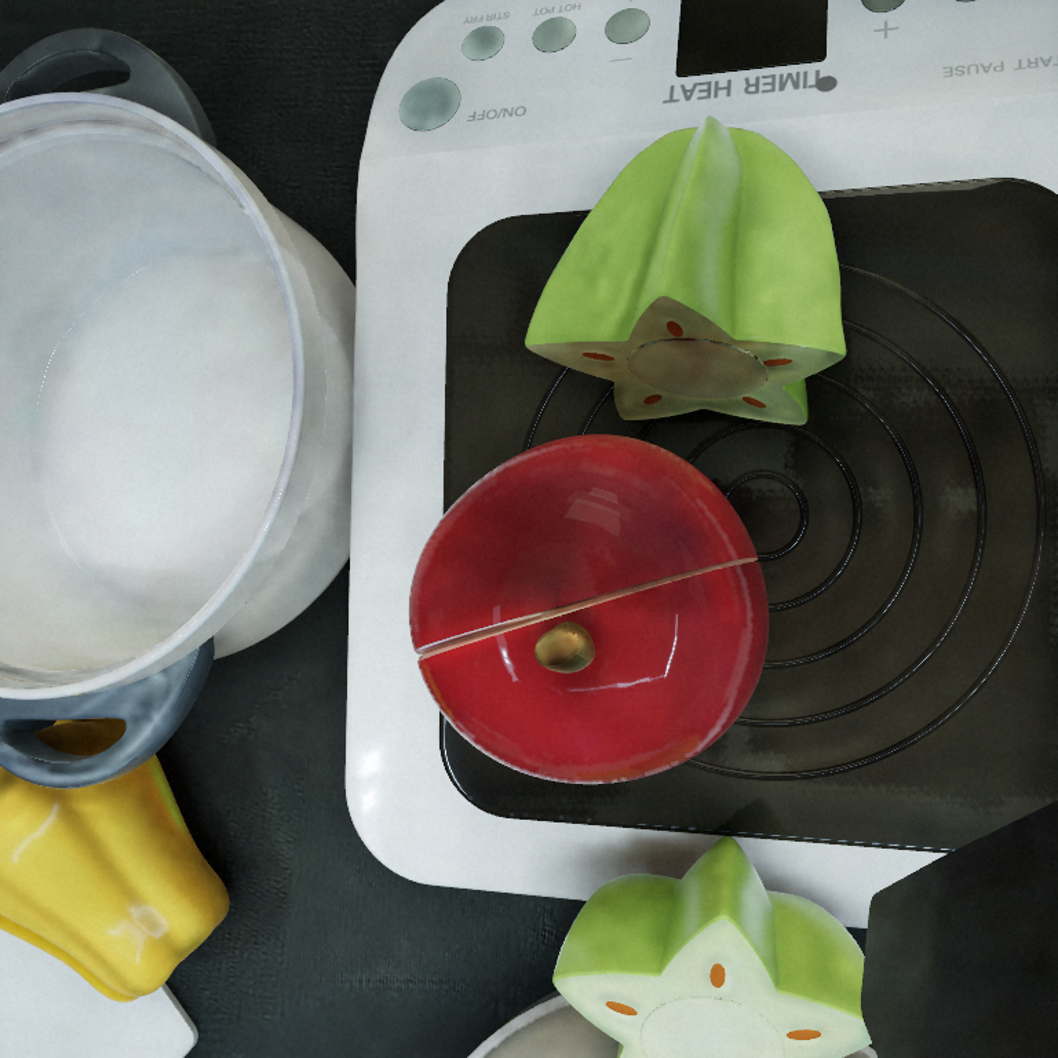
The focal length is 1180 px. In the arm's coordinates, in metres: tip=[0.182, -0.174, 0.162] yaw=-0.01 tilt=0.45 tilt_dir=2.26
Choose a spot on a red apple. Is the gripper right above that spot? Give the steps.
Red apple: at (565, 719)
Spot straight below the gripper: (673, 752)
Offset right in the image ≈ -0.005 m
Offset up in the image ≈ 0.012 m
Image right, in the arm's axes = (cos(yaw), sin(yaw)) = (cos(-0.01), sin(-0.01)) = (1.000, -0.010)
Image up, in the arm's axes = (-sin(yaw), cos(yaw)) = (0.010, 1.000)
Move = offset right · image right + offset up · image up = -0.005 · (1.000, -0.010) + 0.012 · (0.010, 1.000) = (-0.005, 0.012) m
Goal = tip + move = (0.182, -0.174) + (-0.005, 0.012) = (0.177, -0.162) m
Distance to move = √((-0.005)² + 0.012²) = 0.013 m
Lined up (within 0.02 m)? 0.013 < 0.02, so yes
